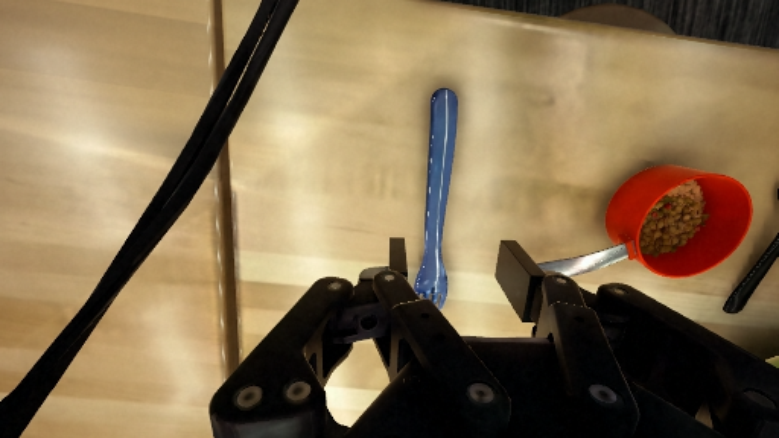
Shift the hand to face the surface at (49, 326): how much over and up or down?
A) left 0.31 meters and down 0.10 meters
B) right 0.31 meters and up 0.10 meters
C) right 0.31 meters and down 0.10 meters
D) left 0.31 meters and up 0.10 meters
A)
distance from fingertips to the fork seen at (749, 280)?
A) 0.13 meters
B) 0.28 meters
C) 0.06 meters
B)
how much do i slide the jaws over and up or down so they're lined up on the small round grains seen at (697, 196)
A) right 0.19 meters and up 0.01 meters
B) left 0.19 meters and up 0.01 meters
A)
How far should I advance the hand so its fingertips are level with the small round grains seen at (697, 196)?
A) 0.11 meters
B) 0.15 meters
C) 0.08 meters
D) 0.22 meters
C)
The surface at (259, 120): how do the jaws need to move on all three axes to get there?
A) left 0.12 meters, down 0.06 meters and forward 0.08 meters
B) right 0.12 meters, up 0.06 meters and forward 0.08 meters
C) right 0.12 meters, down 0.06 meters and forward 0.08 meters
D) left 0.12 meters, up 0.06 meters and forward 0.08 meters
D)
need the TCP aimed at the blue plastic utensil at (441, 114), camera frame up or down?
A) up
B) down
A)
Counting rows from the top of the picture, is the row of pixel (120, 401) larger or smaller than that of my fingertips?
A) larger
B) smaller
A)
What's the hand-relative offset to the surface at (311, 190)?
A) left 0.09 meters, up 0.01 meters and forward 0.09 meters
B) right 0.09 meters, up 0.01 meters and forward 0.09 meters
A)
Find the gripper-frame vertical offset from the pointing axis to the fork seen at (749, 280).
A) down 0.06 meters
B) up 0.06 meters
A)
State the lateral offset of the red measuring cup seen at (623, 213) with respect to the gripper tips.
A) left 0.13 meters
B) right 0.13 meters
B)
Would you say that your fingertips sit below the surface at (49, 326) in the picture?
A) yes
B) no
B)
